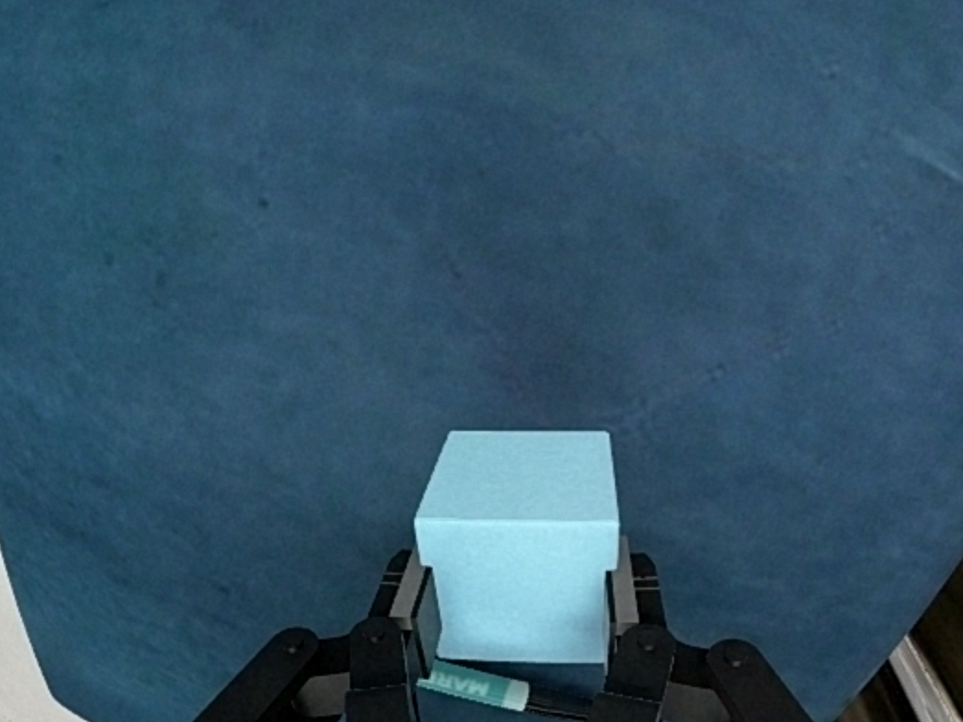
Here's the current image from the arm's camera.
- gripper line-up move for the teal marker located at (450, 675): 5.2 centimeters left, 15.0 centimeters down
- the teal marker located at (450, 675) forward offset from the jaw tips along the gripper's pointing direction: 8.9 centimeters
